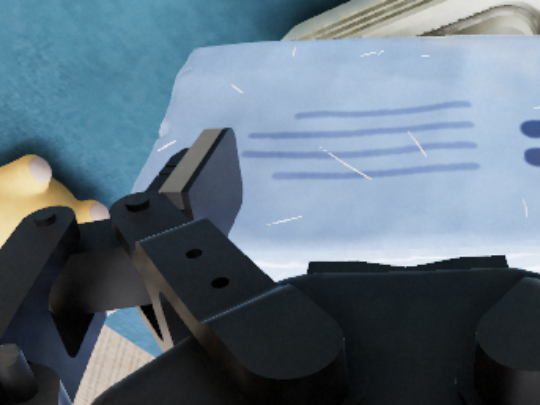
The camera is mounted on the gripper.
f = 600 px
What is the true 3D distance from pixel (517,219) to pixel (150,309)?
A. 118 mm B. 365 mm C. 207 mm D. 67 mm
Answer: A
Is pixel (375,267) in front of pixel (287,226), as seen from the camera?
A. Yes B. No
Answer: A
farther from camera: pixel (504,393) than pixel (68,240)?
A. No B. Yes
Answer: A
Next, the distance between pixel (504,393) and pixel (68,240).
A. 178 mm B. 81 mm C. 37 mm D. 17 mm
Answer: B
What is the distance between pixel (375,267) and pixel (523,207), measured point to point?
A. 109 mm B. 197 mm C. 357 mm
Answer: A
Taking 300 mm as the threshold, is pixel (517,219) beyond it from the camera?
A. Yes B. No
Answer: B
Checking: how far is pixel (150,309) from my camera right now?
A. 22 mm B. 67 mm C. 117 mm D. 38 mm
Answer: C
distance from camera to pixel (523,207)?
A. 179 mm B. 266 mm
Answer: A
